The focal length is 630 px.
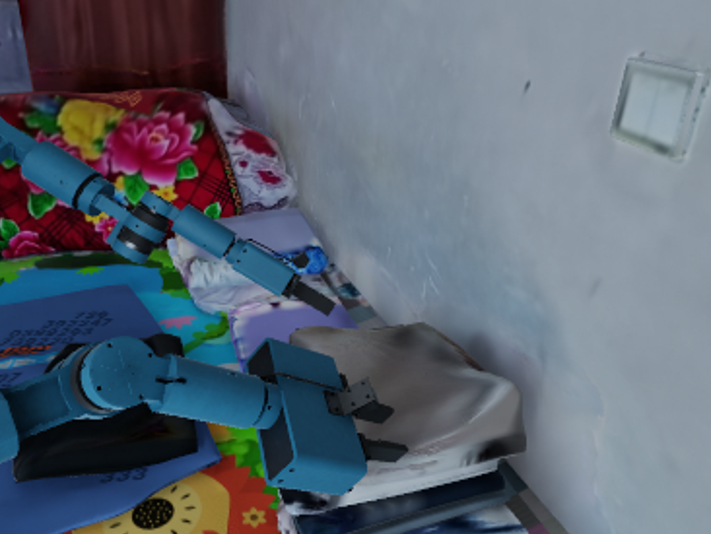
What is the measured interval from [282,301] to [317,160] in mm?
392

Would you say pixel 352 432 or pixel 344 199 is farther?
pixel 344 199

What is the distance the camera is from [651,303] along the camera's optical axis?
2.198ft

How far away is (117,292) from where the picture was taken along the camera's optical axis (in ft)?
4.36

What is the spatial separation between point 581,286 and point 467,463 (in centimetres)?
25.3

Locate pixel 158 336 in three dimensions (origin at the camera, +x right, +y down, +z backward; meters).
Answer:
(-0.338, 0.120, -1.087)

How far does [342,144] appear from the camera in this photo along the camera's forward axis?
136.0 centimetres

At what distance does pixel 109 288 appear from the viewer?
4.404 feet

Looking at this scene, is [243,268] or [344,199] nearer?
[243,268]

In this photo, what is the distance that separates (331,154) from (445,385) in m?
0.78

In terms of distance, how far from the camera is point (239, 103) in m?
2.06

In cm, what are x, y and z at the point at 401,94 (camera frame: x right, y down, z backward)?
(8.1, -30.4, -109.6)

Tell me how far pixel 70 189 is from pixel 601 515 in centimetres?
85.9

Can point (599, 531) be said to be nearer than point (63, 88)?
Yes

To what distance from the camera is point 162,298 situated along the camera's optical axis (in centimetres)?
134.6

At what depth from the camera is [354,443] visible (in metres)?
0.59

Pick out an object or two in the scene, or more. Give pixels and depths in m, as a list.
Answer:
- wall switch (659, 92): 0.607 m
- folded dark garment (393, 509): 0.753 m

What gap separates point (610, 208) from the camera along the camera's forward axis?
2.301 ft
